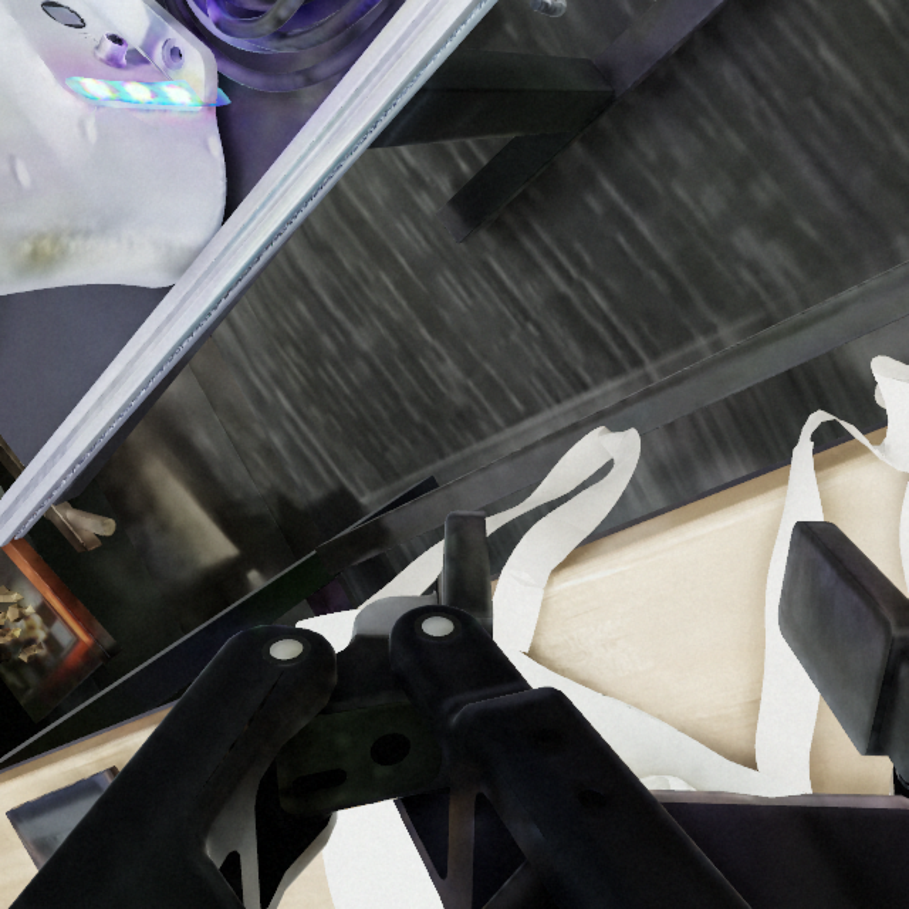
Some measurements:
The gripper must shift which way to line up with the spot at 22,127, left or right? Left.
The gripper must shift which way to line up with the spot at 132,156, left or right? Left.
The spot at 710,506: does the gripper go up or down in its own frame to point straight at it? Down.
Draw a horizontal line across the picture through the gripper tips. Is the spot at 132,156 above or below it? Above.
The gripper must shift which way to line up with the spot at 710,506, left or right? Right.
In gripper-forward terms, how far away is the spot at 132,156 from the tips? 366 mm.
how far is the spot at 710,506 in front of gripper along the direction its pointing 214 mm.
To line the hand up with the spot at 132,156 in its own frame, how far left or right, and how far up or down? Left by 198 mm, then up by 48 mm.
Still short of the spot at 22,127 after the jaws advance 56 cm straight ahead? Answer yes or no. No.
